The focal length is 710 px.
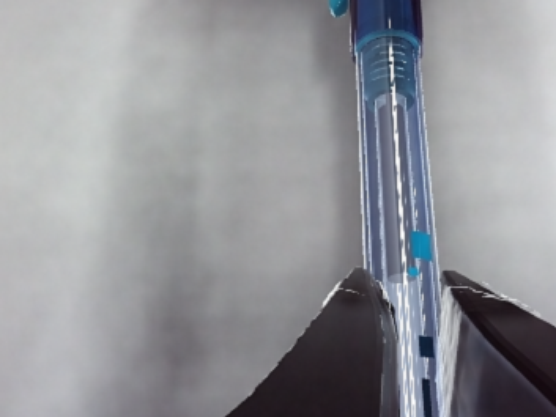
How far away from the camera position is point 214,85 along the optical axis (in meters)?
0.15

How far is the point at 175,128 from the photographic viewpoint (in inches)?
5.85

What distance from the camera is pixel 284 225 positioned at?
139mm

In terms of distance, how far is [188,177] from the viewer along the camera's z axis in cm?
14.4

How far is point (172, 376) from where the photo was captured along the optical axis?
12.6cm

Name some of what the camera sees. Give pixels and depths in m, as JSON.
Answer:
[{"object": "pen cap", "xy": [388, 8], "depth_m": 0.112}]

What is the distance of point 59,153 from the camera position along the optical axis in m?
0.15

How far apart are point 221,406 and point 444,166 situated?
0.215ft

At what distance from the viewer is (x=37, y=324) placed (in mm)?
130

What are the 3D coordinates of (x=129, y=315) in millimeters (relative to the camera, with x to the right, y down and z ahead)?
(-27, 20, 131)

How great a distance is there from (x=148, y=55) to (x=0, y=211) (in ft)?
0.15

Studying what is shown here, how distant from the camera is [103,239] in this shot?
138mm

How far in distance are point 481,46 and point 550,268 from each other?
0.177 feet

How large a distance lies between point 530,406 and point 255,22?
0.12 metres

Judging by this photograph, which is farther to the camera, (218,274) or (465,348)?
(218,274)

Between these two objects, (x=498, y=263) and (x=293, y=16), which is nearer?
(x=498, y=263)

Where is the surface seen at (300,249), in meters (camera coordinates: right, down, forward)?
(0.004, 0.008, 0.137)
